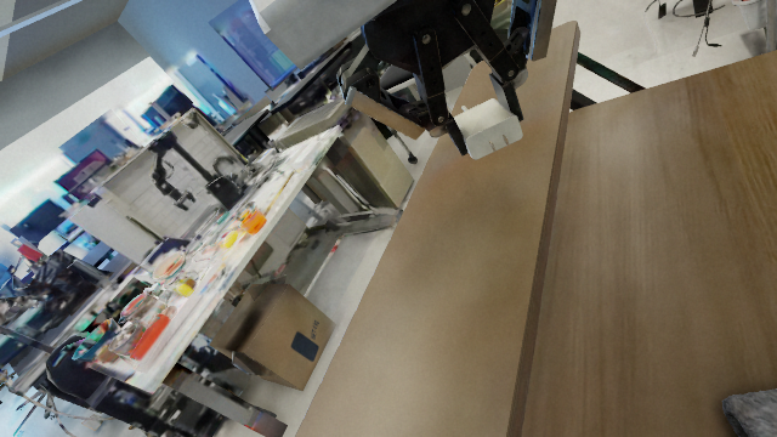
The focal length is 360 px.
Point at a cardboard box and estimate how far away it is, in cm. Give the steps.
Position in the image: (293, 324)
Edge pixels: (238, 304), (318, 361)
Size in the image = sqrt((318 - 238)**2 + (361 - 304)**2) = 98 px
Physical size ~ 42.8 cm
Depth = focal length * physical size / size in the image = 360 * 42.8 / 98 = 157.2 cm
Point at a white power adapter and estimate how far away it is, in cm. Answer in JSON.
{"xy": [483, 121], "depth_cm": 26.1}
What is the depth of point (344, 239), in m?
2.165
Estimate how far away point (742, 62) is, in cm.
43.2
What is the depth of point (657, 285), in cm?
31.1
